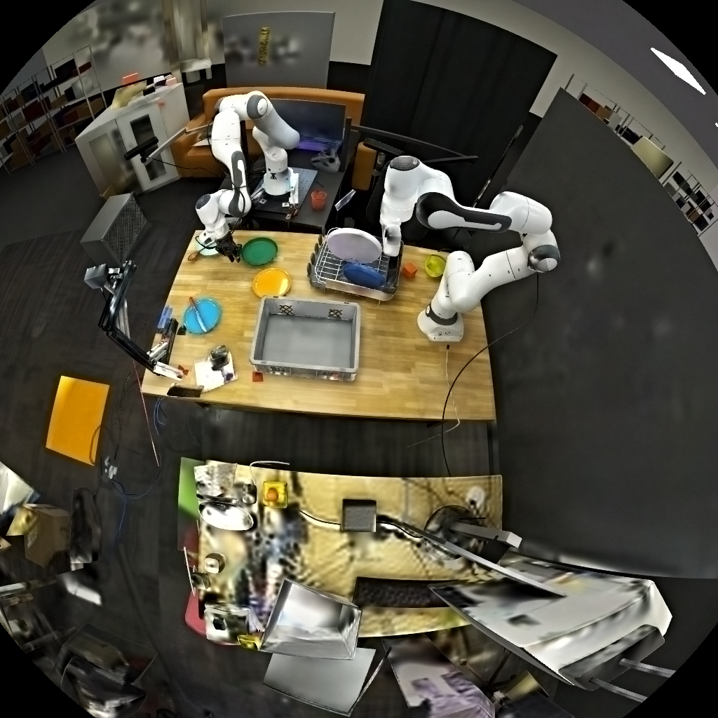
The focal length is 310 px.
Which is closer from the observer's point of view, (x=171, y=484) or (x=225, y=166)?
(x=171, y=484)

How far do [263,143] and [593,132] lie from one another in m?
1.41

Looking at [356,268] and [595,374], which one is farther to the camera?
[356,268]

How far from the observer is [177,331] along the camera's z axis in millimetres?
1177

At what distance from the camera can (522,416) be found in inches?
47.37

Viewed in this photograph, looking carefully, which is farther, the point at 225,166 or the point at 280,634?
the point at 225,166

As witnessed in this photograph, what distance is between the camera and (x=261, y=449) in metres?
1.72

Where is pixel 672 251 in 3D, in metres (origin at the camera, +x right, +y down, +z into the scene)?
(0.846, -0.291, 0.480)

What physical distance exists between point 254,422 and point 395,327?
3.460 feet

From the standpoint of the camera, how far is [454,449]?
1.89 meters

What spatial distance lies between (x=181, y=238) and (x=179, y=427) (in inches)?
64.61

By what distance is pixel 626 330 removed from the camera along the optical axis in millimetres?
675

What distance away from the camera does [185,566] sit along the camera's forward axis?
4.449ft

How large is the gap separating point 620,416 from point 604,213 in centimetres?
66.7

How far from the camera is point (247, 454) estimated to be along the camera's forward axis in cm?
169.8

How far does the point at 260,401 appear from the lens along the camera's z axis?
1.12 m

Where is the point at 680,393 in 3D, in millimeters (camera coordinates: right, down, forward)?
(818, 87, 469)

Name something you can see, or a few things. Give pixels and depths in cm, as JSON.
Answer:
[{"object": "green plate", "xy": [263, 248], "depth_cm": 139.7}, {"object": "dark blue plate", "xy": [365, 279], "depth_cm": 123.4}, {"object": "gray bin", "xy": [308, 337], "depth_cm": 125.0}, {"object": "pale plate", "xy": [362, 252], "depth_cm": 127.7}, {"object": "yellow plate", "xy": [270, 286], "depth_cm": 131.9}]
